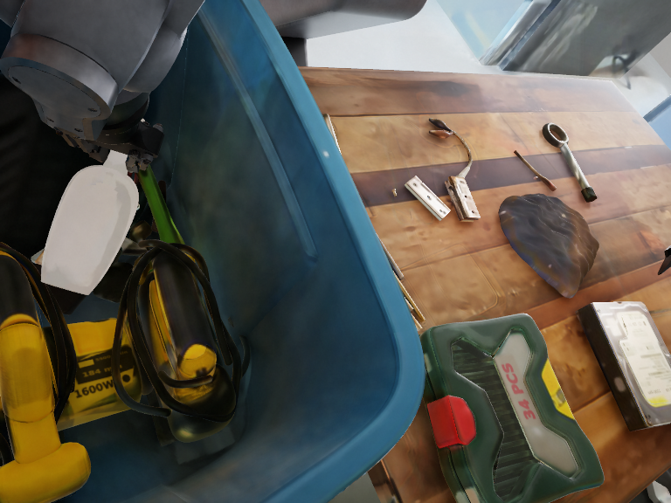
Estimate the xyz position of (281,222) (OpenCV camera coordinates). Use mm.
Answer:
(-51, -28, 462)

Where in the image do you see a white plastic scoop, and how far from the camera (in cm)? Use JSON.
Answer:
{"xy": [97, 224], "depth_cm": 52.8}

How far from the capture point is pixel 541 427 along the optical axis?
1.511 ft

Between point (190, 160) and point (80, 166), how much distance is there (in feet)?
0.518

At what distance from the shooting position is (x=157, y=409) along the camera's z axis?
506 mm

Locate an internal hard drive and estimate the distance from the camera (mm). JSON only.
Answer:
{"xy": [632, 355], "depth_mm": 575}

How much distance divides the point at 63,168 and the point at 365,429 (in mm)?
558

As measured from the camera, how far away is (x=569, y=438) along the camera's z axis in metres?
0.463

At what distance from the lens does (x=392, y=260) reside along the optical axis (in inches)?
20.66

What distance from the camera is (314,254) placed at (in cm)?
42.9

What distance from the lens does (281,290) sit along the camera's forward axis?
1.627 ft

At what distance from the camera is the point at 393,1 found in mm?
751

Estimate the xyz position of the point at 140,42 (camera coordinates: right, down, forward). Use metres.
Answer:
(-0.107, -0.115, 0.266)

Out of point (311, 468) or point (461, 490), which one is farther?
point (461, 490)

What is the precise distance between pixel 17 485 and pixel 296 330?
0.279 m

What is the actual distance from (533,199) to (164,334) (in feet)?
1.671

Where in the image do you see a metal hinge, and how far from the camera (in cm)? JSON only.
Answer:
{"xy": [463, 194], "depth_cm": 62.8}

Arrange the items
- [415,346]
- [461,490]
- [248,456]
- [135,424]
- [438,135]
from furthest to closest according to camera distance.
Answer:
[438,135], [135,424], [248,456], [461,490], [415,346]

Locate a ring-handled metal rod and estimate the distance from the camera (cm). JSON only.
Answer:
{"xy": [564, 148], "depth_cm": 80.3}

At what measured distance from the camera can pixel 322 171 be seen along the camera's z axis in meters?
0.399

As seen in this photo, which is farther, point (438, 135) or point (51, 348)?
point (438, 135)
